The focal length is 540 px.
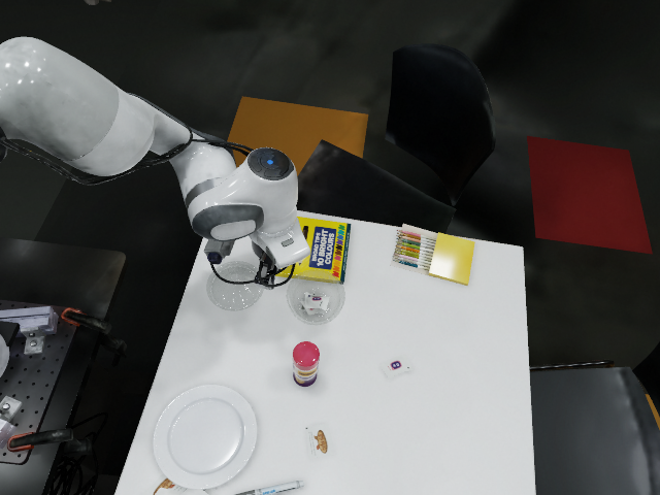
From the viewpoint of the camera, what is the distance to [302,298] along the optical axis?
3.865 ft

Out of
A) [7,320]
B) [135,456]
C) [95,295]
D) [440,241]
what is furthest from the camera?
[440,241]

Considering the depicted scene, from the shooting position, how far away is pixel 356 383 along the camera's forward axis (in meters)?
1.088

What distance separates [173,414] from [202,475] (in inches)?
5.07

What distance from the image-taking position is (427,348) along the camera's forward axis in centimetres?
113.7

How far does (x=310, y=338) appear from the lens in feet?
3.723

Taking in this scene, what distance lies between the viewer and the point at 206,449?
1.003 meters

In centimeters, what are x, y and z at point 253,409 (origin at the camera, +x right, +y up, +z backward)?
(-14.8, -31.5, -104.8)

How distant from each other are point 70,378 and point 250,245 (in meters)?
0.453

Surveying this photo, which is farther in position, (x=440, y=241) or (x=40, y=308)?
(x=440, y=241)

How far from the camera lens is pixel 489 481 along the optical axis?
0.998 metres

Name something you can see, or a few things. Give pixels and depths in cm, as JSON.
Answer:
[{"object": "yellow box", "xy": [448, 257], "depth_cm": 125.3}, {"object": "white plate", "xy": [199, 435], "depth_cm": 101.5}]

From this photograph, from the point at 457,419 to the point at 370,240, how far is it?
44.7 centimetres

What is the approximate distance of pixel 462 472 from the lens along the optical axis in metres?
1.004

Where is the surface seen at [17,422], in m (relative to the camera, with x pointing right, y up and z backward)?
(-0.567, -0.317, -0.993)

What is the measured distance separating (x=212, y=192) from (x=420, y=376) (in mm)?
579

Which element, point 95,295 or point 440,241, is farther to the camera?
point 440,241

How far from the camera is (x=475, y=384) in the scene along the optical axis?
1.100m
